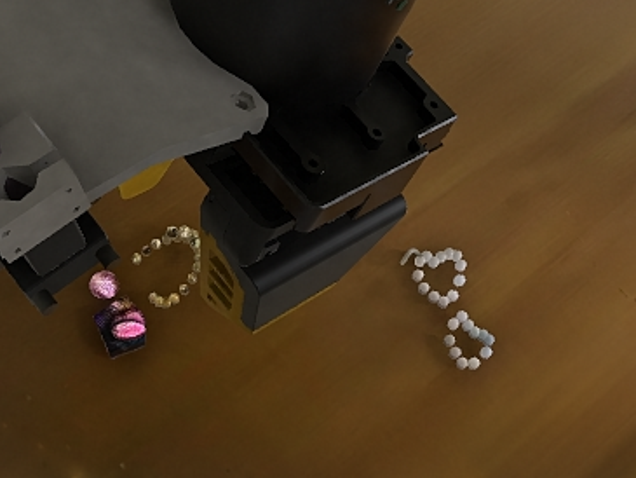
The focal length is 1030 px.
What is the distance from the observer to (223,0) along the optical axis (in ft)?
0.76

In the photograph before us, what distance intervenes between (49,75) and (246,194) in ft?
0.18

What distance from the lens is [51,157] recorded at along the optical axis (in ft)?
0.64

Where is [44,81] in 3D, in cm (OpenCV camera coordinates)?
(-6.0, -3.4, 22.4)

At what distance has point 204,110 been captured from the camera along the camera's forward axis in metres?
0.23

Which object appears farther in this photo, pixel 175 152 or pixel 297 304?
pixel 297 304

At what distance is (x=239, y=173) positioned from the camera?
25.4 centimetres

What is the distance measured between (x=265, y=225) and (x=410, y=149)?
0.04m

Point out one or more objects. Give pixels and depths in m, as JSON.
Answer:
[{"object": "gold hoop earring", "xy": [194, 234], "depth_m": 0.364}, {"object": "white pearl earring", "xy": [457, 257], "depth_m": 0.379}]

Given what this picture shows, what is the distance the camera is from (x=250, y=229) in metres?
0.25

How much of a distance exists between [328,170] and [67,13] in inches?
2.75

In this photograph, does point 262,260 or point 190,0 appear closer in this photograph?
point 190,0

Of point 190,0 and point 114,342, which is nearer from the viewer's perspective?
point 190,0

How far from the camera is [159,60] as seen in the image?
23.4 centimetres

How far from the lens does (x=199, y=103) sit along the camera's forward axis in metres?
0.23

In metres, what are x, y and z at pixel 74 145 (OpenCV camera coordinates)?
(-0.052, -0.020, 0.219)

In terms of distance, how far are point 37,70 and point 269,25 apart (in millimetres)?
52

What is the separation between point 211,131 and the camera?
0.23 m
